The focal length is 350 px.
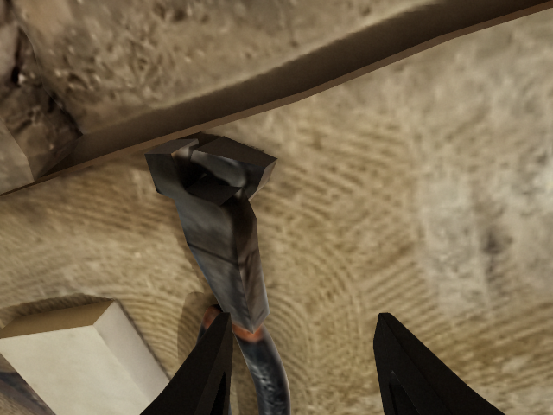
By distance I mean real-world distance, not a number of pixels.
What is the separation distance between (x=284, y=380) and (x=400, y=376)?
0.414 ft

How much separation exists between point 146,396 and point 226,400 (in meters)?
0.17

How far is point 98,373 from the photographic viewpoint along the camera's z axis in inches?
8.69

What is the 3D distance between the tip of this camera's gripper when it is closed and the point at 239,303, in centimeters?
7.1

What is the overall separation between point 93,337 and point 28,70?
0.492 feet

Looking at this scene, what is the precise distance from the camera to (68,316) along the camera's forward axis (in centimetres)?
21.9

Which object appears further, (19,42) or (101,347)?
(101,347)

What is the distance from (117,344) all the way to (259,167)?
0.15 m

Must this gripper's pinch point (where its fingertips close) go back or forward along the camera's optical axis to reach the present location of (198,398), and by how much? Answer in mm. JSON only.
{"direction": "back", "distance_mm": 38}

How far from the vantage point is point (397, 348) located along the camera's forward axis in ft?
0.27

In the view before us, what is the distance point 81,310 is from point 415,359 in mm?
212

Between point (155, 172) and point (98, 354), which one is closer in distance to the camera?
point (155, 172)

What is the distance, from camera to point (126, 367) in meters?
0.21

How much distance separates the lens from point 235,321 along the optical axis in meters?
0.18

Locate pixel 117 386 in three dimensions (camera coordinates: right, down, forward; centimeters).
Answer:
(-10.1, 11.3, 22.2)

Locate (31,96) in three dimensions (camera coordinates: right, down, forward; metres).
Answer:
(-0.130, -0.059, 0.185)

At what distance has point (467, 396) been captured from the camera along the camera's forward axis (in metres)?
0.06

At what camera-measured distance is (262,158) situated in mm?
144

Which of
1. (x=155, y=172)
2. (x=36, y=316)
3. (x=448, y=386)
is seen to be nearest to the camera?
(x=448, y=386)

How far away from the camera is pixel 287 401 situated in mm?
198

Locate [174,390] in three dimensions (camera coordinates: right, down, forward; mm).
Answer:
(-19, 34, 65)

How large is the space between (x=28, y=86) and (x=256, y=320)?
16.9 centimetres

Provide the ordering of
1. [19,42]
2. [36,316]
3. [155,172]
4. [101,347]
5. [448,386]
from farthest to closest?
[36,316] > [101,347] > [19,42] > [155,172] > [448,386]

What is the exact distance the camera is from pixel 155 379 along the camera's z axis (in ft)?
0.77

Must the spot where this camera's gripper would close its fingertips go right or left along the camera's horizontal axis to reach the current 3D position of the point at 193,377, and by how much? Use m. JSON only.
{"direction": "left", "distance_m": 0.024}

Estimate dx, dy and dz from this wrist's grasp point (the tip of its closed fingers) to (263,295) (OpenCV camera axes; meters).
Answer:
(-0.014, 0.009, 0.074)

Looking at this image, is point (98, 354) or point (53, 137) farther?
point (98, 354)
